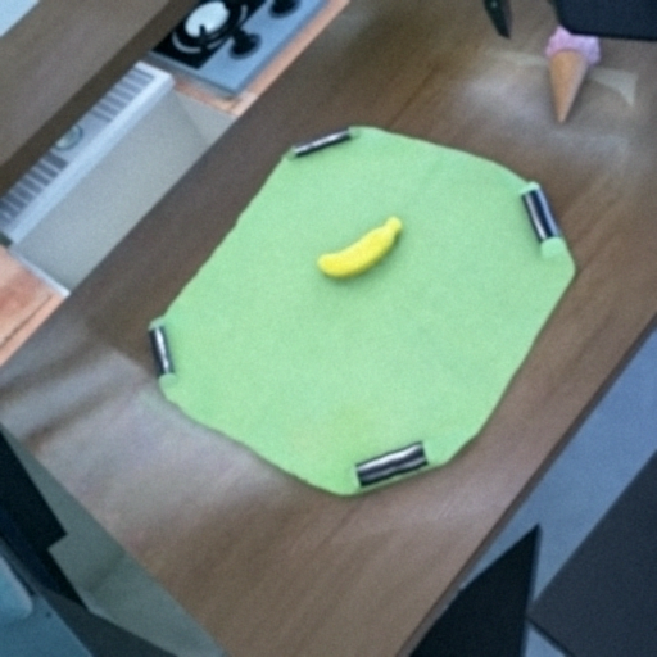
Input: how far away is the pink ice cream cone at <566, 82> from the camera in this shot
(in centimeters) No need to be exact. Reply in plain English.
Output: The camera is separated from the pink ice cream cone at <566, 82> by 73cm.
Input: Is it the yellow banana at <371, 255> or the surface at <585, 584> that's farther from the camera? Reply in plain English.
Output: Comparing the surface at <585, 584> and the yellow banana at <371, 255>, the more distant object is the yellow banana at <371, 255>.
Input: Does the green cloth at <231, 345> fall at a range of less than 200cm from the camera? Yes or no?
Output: Yes
